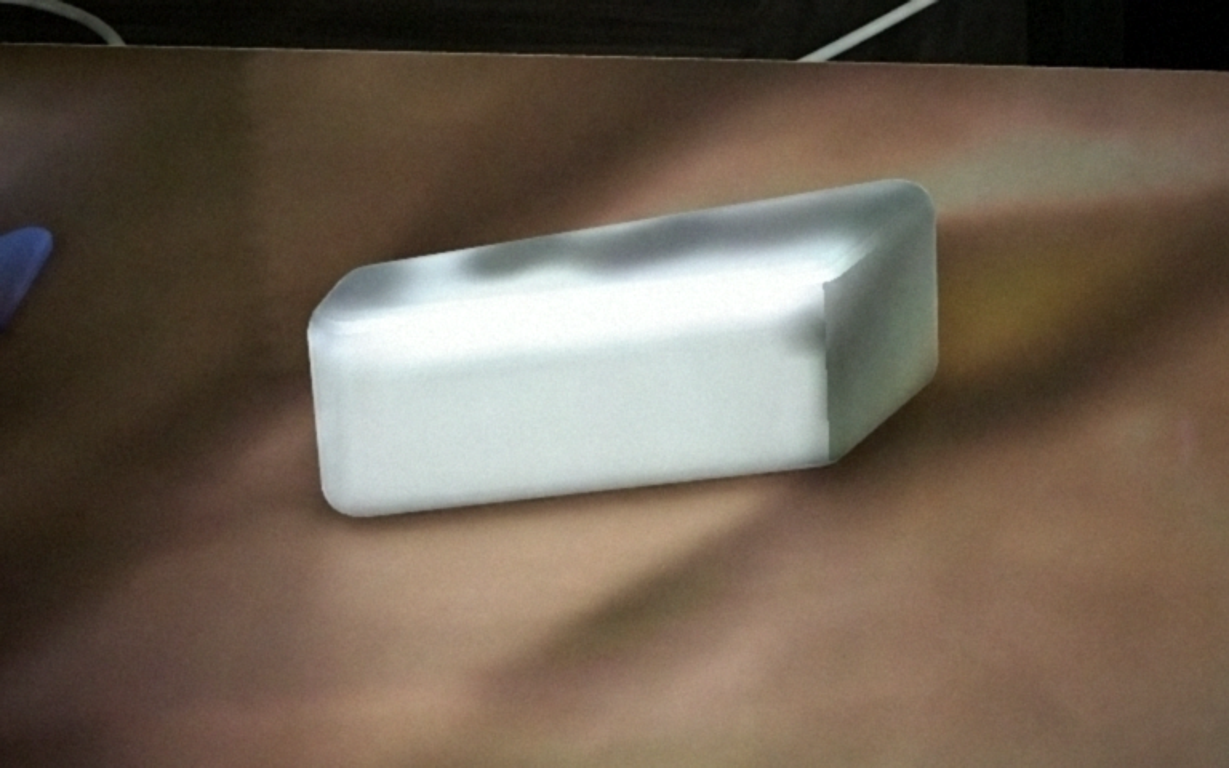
Q: Please estimate the real-world length of the white block, taking its longest visible dimension. (in cm)
A: 8.1
Q: For a 2 centimetres opening, is the white block narrow enough? True or false?
A: false
Q: What depth would a depth sensor at the camera report for the white block? (in cm)
A: 56.3
